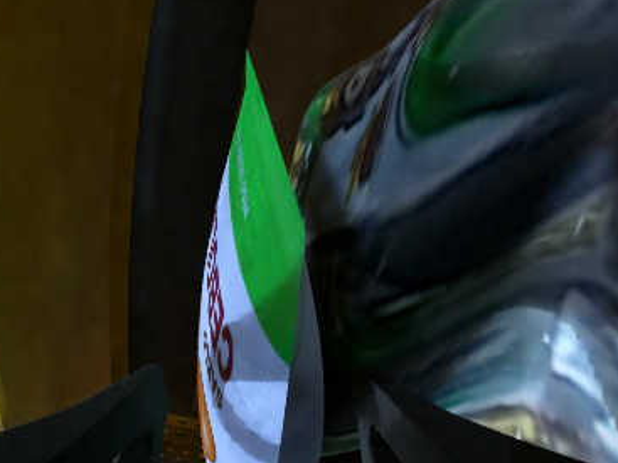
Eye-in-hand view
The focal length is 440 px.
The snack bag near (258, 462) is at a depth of 8.9 cm.
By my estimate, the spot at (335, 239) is 12.0 cm from the camera.
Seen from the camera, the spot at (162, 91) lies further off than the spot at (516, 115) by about 34.5 cm.
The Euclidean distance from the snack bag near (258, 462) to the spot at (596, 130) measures 11.1 cm.
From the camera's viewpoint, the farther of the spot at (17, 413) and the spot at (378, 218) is the spot at (17, 413).
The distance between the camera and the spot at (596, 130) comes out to 9.0 cm.
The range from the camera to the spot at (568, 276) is 10.6 cm.
